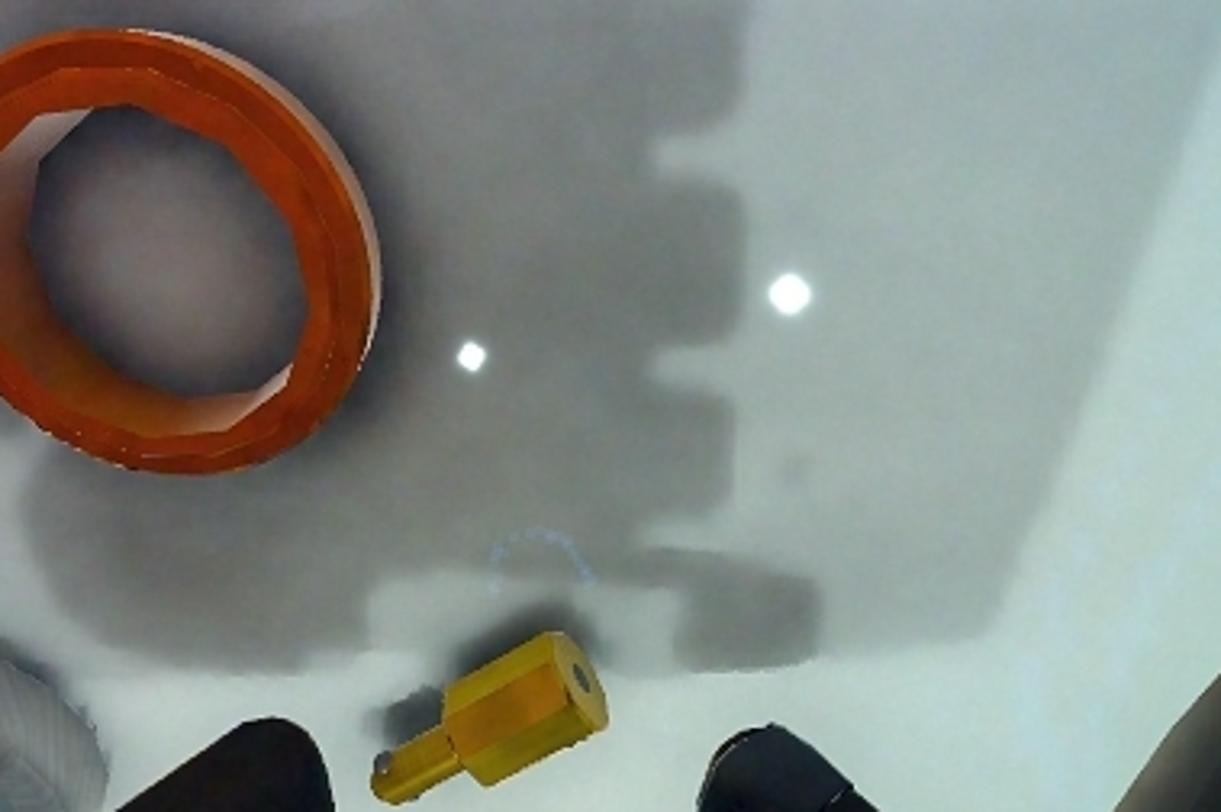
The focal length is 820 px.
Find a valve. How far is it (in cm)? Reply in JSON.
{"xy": [510, 694], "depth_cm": 10.4}
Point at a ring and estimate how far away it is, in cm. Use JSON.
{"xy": [33, 372], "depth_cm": 8.5}
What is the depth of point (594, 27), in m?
0.080
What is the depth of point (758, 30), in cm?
8.0
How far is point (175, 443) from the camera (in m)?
0.087
